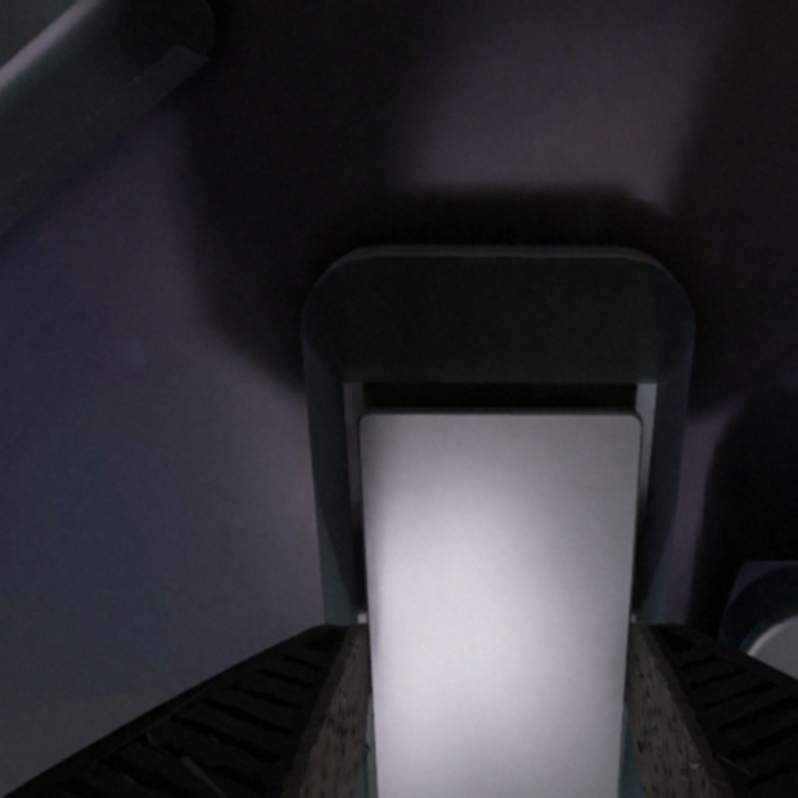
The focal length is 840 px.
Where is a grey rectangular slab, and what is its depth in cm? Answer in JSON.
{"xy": [453, 607], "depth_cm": 8.9}
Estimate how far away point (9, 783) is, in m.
0.141
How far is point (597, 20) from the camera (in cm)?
9.6
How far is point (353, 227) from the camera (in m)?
0.105
